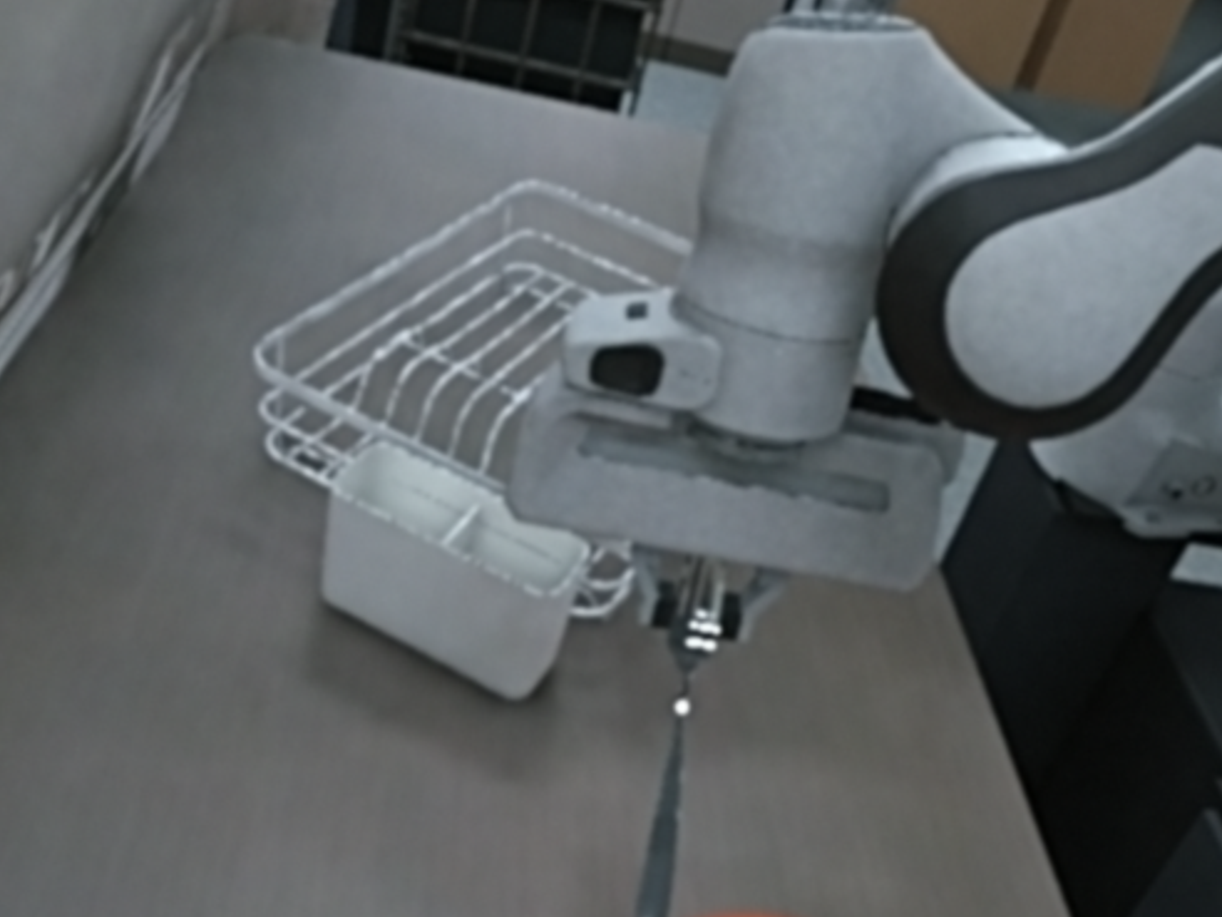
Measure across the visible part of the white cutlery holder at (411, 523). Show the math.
Physical size ≈ 15.4 cm
Edge pixels: (328, 509), (563, 627)
Apparent size = √((563 − 328)² + (627 − 509)²) = 263 px
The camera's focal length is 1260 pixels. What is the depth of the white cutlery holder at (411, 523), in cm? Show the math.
Depth = focal length × physical size ÷ apparent size = 1260 × 15.4 ÷ 263 = 73.8 cm
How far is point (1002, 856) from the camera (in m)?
0.757
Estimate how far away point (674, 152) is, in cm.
155.3
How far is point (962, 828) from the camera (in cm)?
76.7
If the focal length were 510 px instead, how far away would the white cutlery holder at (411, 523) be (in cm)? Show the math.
Depth = focal length × physical size ÷ apparent size = 510 × 15.4 ÷ 263 = 29.9 cm
